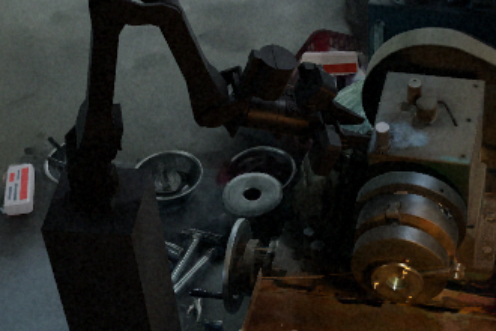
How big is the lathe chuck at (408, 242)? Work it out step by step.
Real size ~ 20.2 cm
Edge pixels: (406, 303), (411, 171)
Size in pixels = sqrt((411 - 406)**2 + (303 - 171)**2) = 132 px
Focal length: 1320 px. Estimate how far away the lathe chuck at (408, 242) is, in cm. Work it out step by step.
Distance = focal length * real size / size in pixels = 1320 * 20.2 / 132 = 202.0 cm
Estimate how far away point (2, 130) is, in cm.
372.1
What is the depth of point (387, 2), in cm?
272.0
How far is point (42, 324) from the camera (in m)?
3.181
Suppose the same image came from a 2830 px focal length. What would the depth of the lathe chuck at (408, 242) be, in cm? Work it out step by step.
Distance = focal length * real size / size in pixels = 2830 * 20.2 / 132 = 433.1 cm
